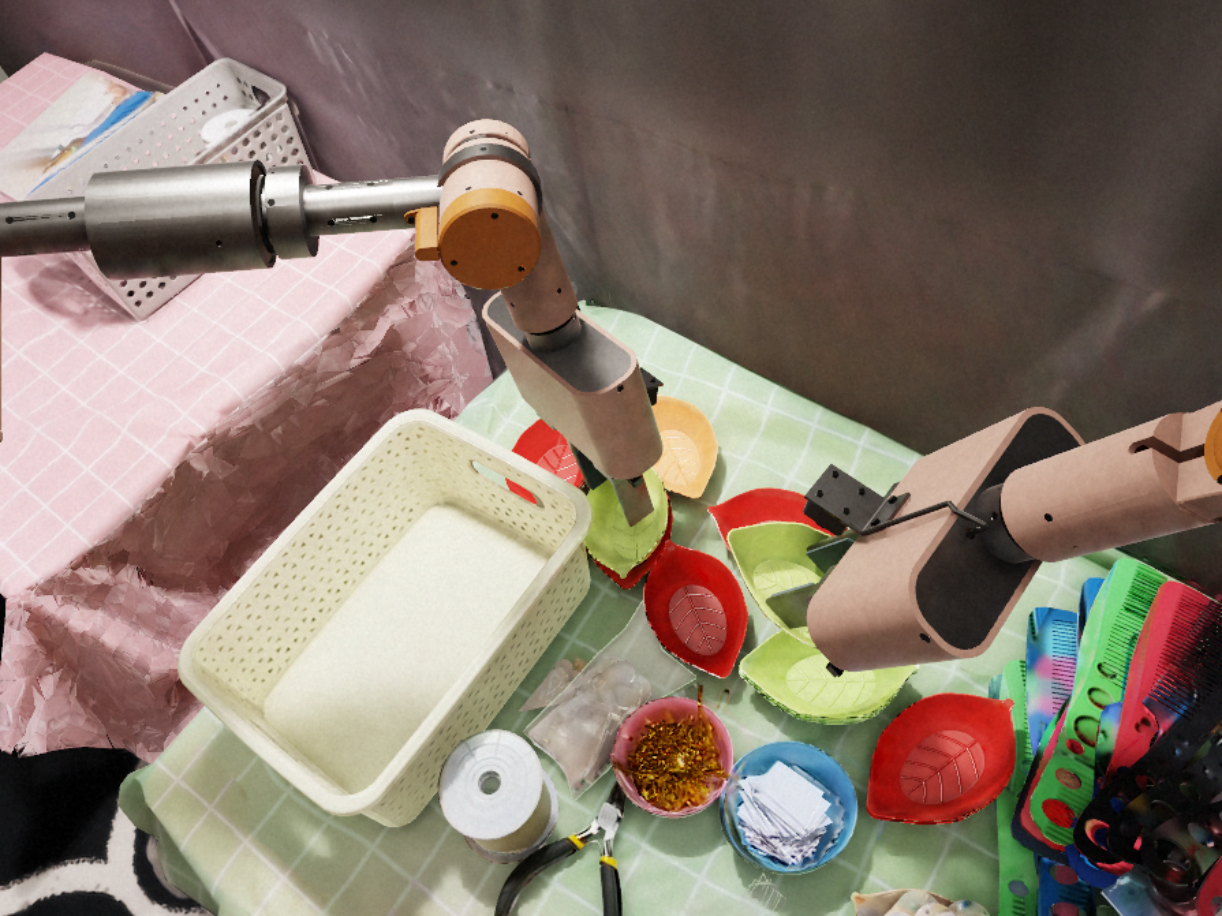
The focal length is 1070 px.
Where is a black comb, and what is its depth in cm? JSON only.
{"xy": [1177, 737], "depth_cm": 65.2}
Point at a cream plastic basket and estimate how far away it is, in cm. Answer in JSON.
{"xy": [306, 647], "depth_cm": 86.2}
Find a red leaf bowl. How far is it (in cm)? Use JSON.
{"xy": [910, 780], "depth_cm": 69.1}
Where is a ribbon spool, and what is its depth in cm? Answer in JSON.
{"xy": [489, 771], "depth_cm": 71.2}
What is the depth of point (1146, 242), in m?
0.56
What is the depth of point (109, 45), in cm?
146.3
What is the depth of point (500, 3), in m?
0.80
